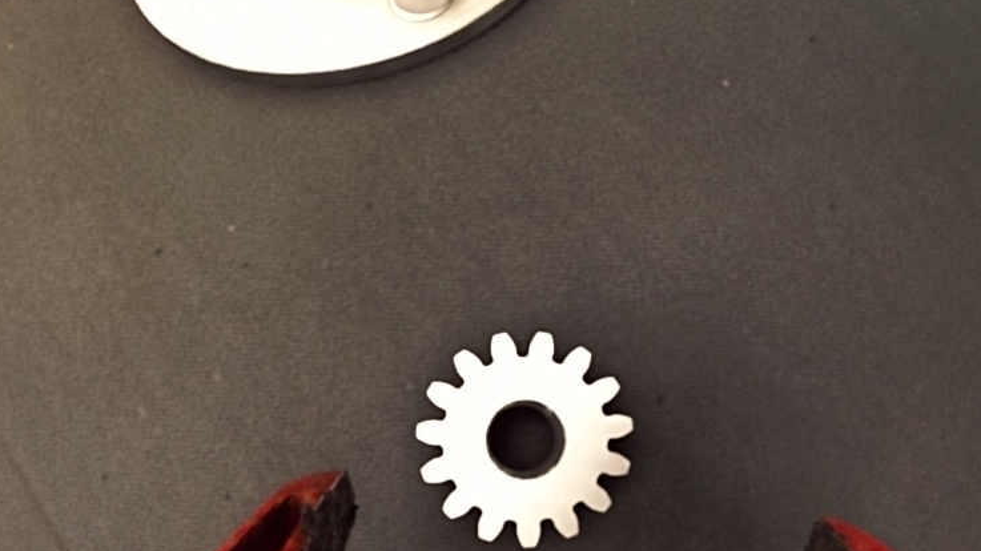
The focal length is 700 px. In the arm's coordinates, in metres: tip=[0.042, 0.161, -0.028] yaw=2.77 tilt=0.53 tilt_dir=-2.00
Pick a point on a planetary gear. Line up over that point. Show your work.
Planetary gear: pixel (474, 403)
Going straight down, the gripper lands at: (566, 516)
Gap right in the picture ≈ -0.020 m
Gap up in the picture ≈ 0.019 m
Picture right, in the arm's axes = (cos(yaw), sin(yaw)) = (cos(2.77), sin(2.77)) = (-0.932, 0.363)
Picture up, in the arm's axes = (-sin(yaw), cos(yaw)) = (-0.363, -0.932)
Move = gap right · picture right + gap up · picture up = -0.020 · (-0.932, 0.363) + 0.019 · (-0.363, -0.932) = (0.012, -0.025) m
New position = tip + move = (0.042, 0.161) + (0.012, -0.025) = (0.054, 0.136) m
Length of the move = √(0.012² + (-0.025)²) = 0.028 m
Already lined up (within 0.02 m)? 0.028 ≥ 0.02, so no
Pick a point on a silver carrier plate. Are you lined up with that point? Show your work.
Silver carrier plate: pixel (324, 13)
Going straight down, the gripper lands at: (566, 516)
Gap right in the picture ≈ -0.072 m
Gap up in the picture ≈ 0.113 m
Picture right, in the arm's axes = (cos(yaw), sin(yaw)) = (cos(2.77), sin(2.77)) = (-0.932, 0.363)
Picture up, in the arm's axes = (-sin(yaw), cos(yaw)) = (-0.363, -0.932)
Move = gap right · picture right + gap up · picture up = -0.072 · (-0.932, 0.363) + 0.113 · (-0.363, -0.932) = (0.026, -0.131) m
New position = tip + move = (0.042, 0.161) + (0.026, -0.131) = (0.068, 0.030) m
Length of the move = √(0.026² + (-0.131)²) = 0.134 m
Lined up (within 0.02 m)? 0.134 ≥ 0.02, so no
